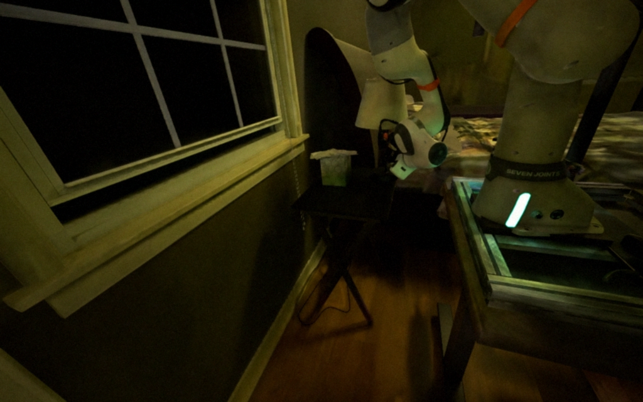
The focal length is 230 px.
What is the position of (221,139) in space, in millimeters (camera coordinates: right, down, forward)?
(-319, -197, 735)

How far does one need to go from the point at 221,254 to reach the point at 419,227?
1176mm

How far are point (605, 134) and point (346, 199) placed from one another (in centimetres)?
177.8

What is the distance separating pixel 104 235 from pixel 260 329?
736mm

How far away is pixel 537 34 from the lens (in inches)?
13.39

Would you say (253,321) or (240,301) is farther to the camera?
(253,321)

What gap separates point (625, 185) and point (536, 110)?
1.066 metres

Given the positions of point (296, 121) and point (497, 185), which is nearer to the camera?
point (497, 185)

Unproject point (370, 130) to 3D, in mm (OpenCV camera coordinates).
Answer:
(263, -381, 1245)

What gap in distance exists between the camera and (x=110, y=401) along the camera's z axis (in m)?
0.471

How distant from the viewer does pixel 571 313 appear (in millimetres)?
360

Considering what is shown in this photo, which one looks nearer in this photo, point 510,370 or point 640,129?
point 510,370

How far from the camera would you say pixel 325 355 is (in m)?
1.028

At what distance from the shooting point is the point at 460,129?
6.045 feet

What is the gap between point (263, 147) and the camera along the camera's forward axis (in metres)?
0.942

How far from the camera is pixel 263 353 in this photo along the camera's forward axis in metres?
1.009

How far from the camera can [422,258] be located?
4.958ft
